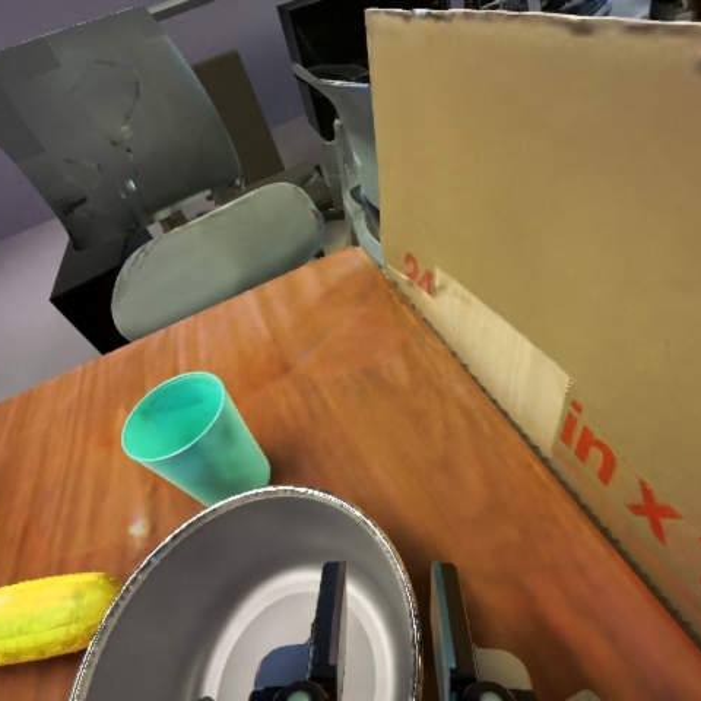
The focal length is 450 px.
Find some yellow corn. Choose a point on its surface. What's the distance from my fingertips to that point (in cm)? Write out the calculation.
Where the fingertips would meet: pixel (389, 587), depth: about 13.8 cm
Yellow corn: pixel (35, 617), depth: about 19.1 cm
Forward = object depth - fingertip depth = 19.1 - 13.8 = 5.3 cm
Right of the fingertips: about -15.0 cm
Down from the fingertips: about 4.1 cm
Straight-line distance = sqrt(forward^2 + right^2 + down^2) = sqrt(5.3^2 + (-15.0)^2 + 4.1^2) = 16.4 cm
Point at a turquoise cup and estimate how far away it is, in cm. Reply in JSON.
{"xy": [211, 463], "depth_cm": 20.3}
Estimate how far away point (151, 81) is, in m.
1.016
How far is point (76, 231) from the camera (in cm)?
111.9
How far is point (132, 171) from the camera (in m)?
1.101
